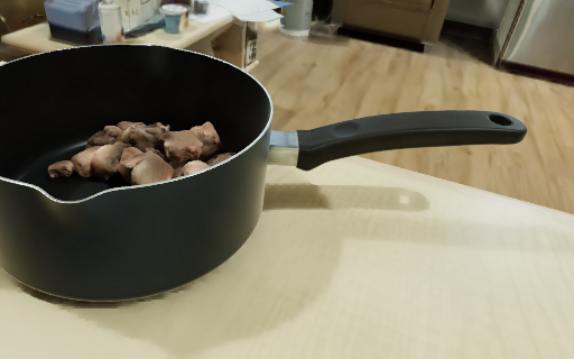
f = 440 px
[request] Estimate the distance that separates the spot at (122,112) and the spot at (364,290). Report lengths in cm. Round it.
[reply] 27 centimeters
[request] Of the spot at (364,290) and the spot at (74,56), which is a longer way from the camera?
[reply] The spot at (74,56)
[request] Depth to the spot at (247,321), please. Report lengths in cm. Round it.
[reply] 27 centimeters
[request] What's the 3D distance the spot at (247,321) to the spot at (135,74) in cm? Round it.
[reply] 24 centimeters
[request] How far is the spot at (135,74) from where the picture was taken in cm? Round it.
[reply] 39 centimeters
